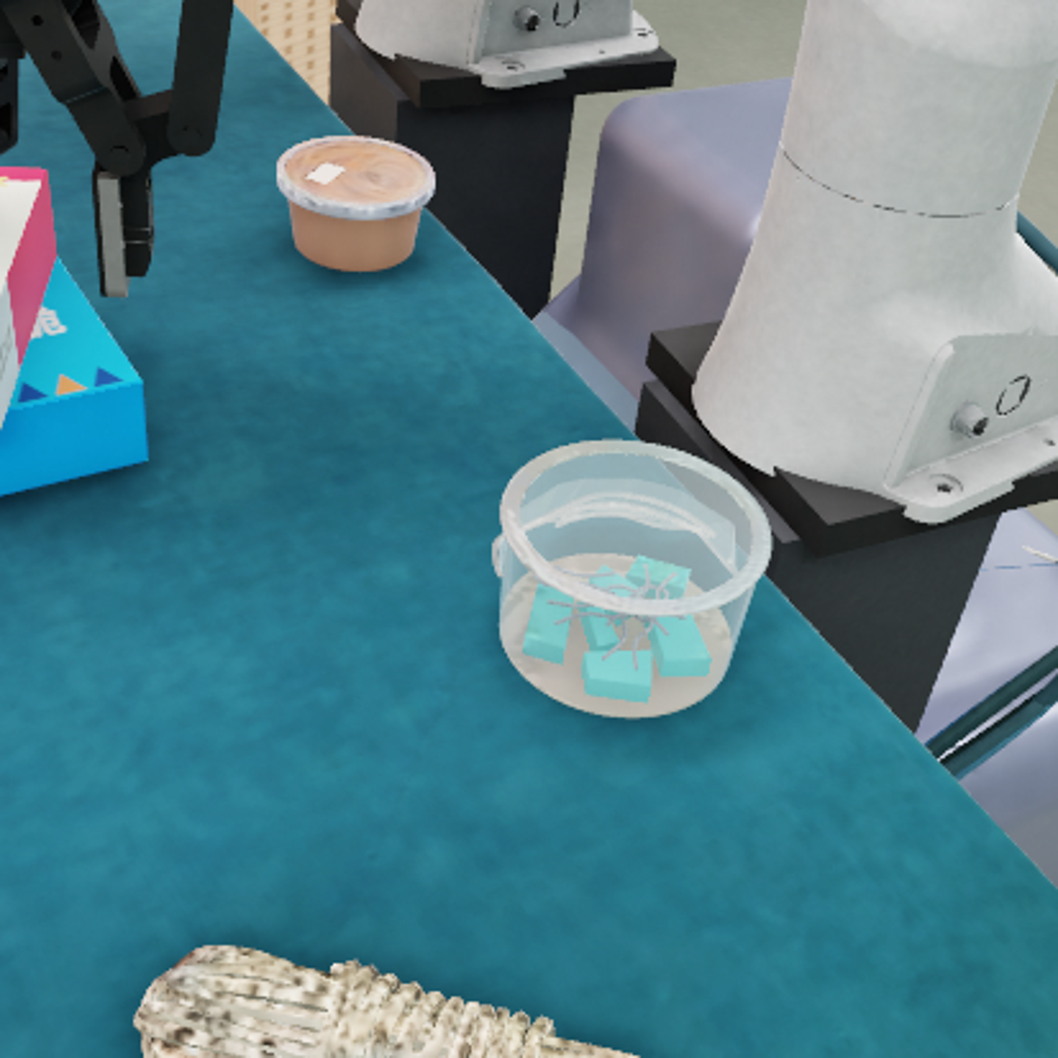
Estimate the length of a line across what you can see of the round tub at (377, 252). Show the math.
Real size ≈ 6.9 cm
Edge pixels: (292, 232), (414, 242)
Size in pixels = sqrt((414 - 292)^2 + (242 - 232)^2) = 122 px
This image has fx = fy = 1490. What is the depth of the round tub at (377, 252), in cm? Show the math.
Distance = focal length * real size / size in pixels = 1490 * 6.9 / 122 = 84.3 cm
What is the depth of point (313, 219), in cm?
82.1
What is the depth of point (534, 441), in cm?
73.7
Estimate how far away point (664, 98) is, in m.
1.008
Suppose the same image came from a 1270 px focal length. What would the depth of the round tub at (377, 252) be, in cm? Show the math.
Distance = focal length * real size / size in pixels = 1270 * 6.9 / 122 = 71.8 cm
